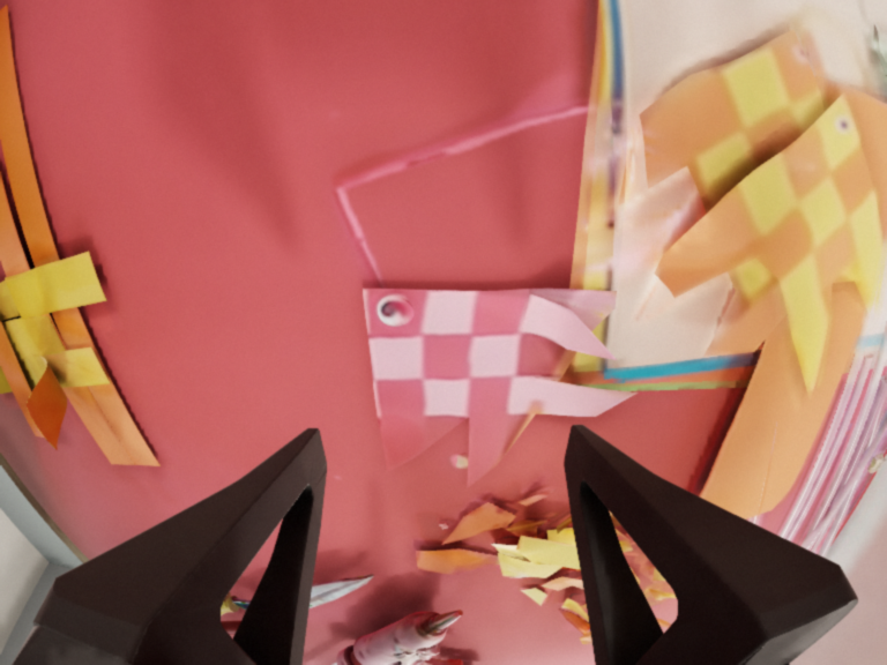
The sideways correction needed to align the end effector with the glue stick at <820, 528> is 244 millimetres to the right.
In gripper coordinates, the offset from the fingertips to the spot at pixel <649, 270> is 64 millimetres to the right, 34 millimetres up and 38 millimetres forward.
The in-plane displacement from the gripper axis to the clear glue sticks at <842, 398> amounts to 195 millimetres to the right and 25 millimetres down.
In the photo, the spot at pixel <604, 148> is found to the right of the gripper.
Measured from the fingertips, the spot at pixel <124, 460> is 172 millimetres away.
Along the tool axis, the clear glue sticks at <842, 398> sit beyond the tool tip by 37 millimetres.
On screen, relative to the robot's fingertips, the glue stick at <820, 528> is lower.
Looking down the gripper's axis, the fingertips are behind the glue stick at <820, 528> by 28 millimetres.
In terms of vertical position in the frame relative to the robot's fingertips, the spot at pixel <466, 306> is further up.
